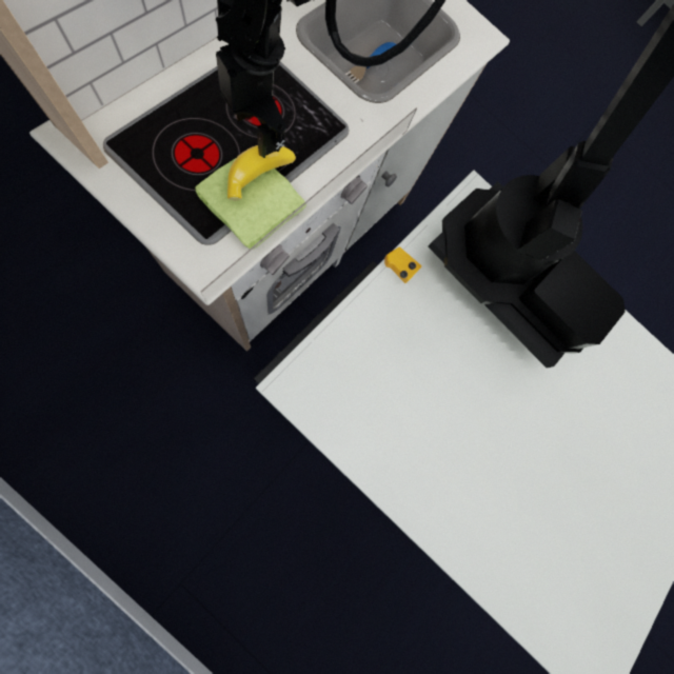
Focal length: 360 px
the yellow banana at (245,174) distance from viewpoint:
457 millimeters
3D distance between the oven door at (322,239) and the yellow banana at (245,174):
211 millimeters
3D dist point (575,491) to point (566,502):
21 millimeters
